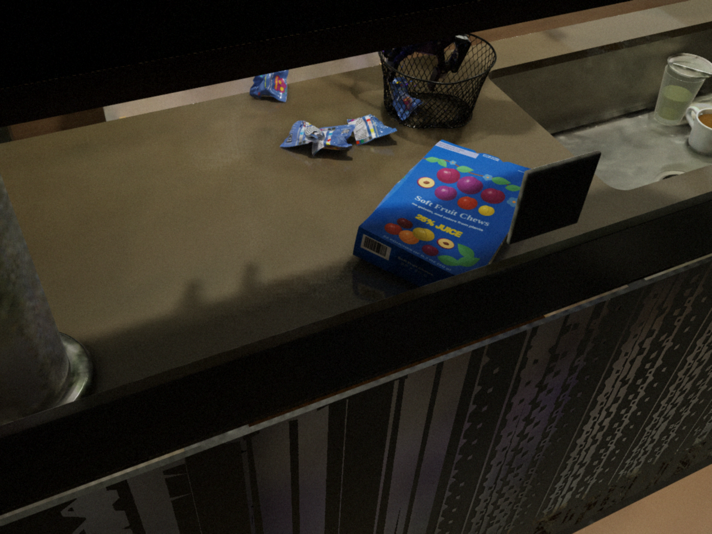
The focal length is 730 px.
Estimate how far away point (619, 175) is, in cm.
147.8
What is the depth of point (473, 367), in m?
0.986
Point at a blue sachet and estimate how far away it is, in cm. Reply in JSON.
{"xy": [363, 126], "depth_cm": 120.4}
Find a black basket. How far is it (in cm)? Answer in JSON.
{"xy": [466, 117], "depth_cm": 124.5}
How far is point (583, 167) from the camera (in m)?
0.788
